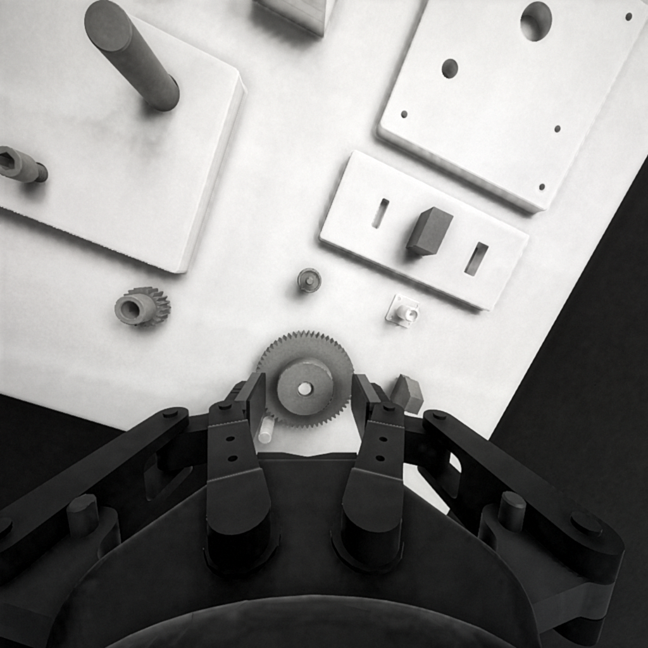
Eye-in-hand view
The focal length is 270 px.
Which way and how far, horizontally and vertically, to line the fingers up with the large gray gear at pixel <281, 380>?
=> 0.6 inches to the left, then 0.2 inches up
To grab the small grey gear at pixel <135, 305>, do I steer left or right?
=> Left
For the next grasp on the point at <504, 115>, shift left or shift right?
=> Right
